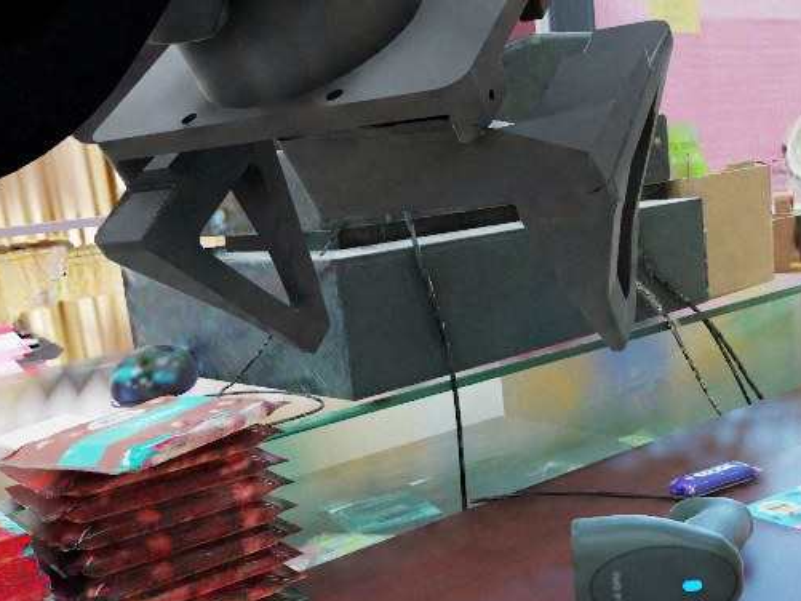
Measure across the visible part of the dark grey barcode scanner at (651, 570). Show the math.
Actual size ~ 8.7 cm
Edges: (574, 577), (743, 563)
Apparent size = sqrt((743 - 574)**2 + (577 - 563)**2) = 170 px
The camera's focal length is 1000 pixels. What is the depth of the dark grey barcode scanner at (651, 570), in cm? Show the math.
Distance from the camera = focal length * actual size / apparent size = 1000 * 8.7 / 170 = 51.2 cm
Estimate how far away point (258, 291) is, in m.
0.298
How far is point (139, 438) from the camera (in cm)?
49.9
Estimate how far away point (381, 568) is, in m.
0.679
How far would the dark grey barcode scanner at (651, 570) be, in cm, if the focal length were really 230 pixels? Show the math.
Distance from the camera = focal length * actual size / apparent size = 230 * 8.7 / 170 = 11.8 cm
